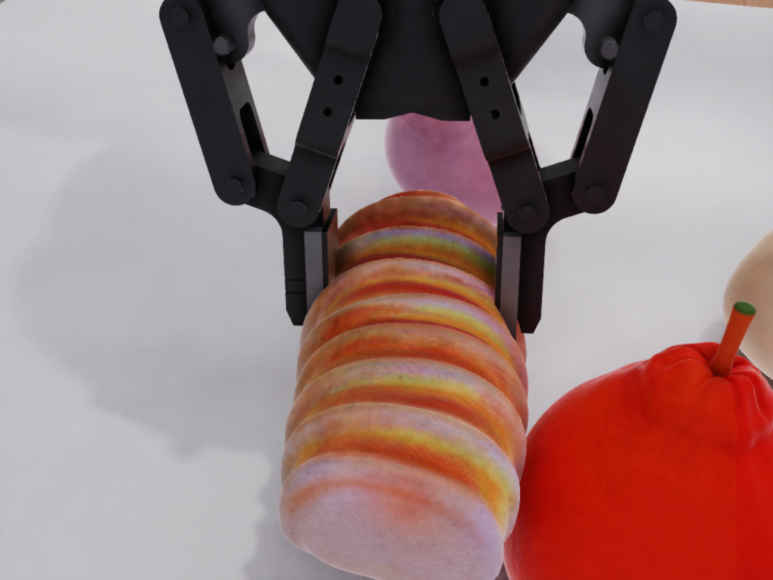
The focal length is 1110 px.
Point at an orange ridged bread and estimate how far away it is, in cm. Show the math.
Pixel: (385, 387)
Edges: (295, 371), (526, 400)
Size in pixels = √((526 − 295)² + (400 − 371)²) = 233 px
Physical size ≈ 6.2 cm
Depth = focal length × physical size / size in pixels = 1110 × 6.2 / 233 = 29.5 cm
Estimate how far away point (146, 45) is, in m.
0.606
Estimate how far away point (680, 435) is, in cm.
25.9
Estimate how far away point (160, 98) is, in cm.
55.6
